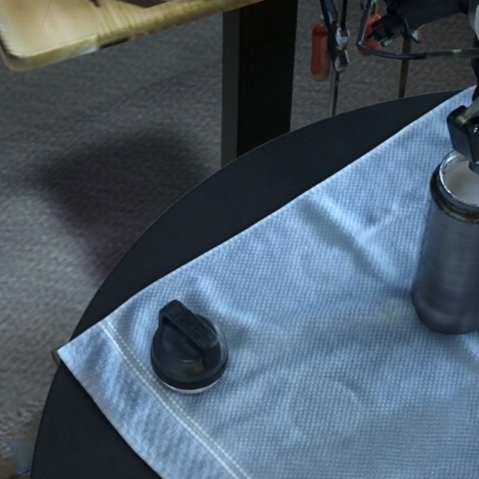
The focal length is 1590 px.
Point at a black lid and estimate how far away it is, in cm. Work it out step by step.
Location: (194, 344)
Edge pixels: (168, 386), (205, 315)
Size in the image = sqrt((205 - 168)**2 + (386 - 315)**2) = 80 px
Real size ~ 7.9 cm
Depth = focal length * real size / size in the image = 1590 * 7.9 / 80 = 157.0 cm
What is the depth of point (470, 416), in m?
1.573
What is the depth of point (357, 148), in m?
1.781
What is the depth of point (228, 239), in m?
1.710
